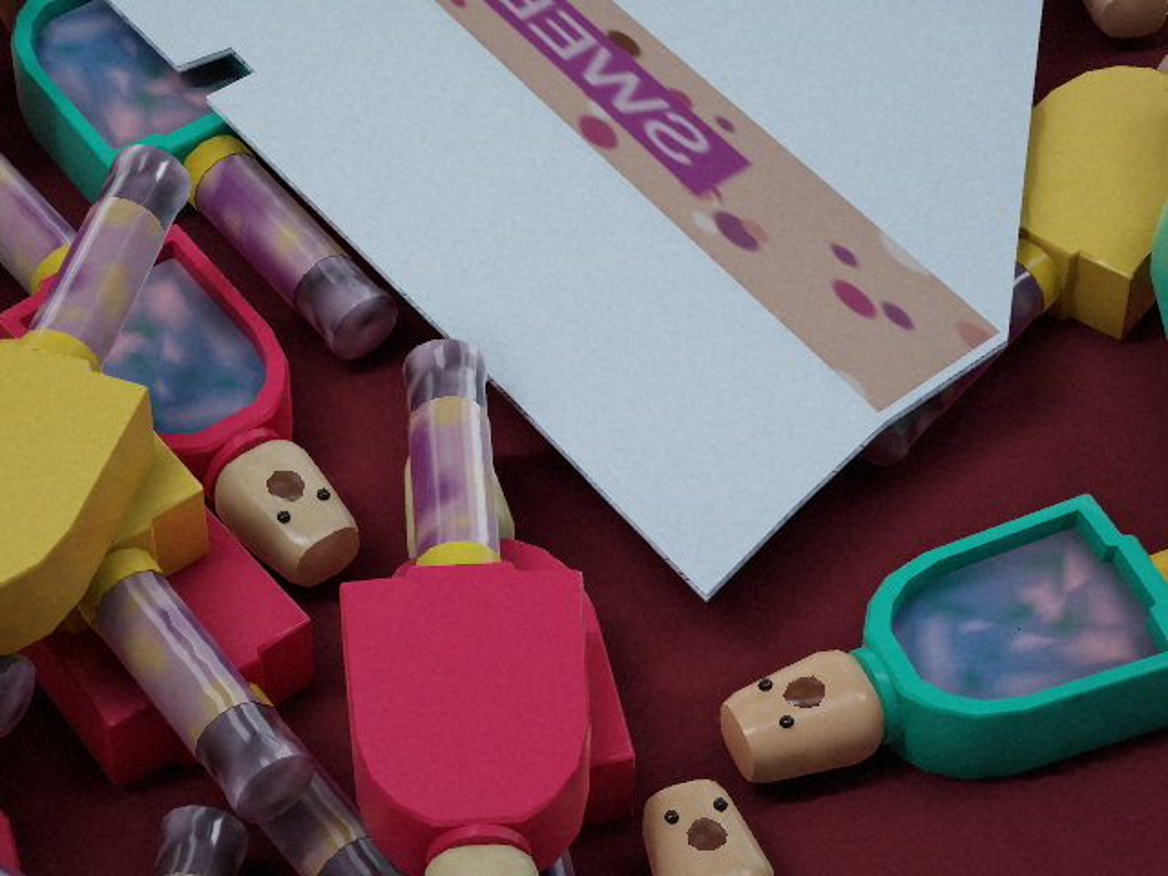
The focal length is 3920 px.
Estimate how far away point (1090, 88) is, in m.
1.077
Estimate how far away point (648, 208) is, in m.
1.040
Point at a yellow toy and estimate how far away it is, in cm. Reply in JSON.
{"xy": [161, 537], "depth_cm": 94.6}
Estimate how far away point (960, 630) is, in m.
0.959
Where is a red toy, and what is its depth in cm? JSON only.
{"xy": [462, 740], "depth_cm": 89.5}
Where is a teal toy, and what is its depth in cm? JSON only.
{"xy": [1013, 648], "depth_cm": 95.5}
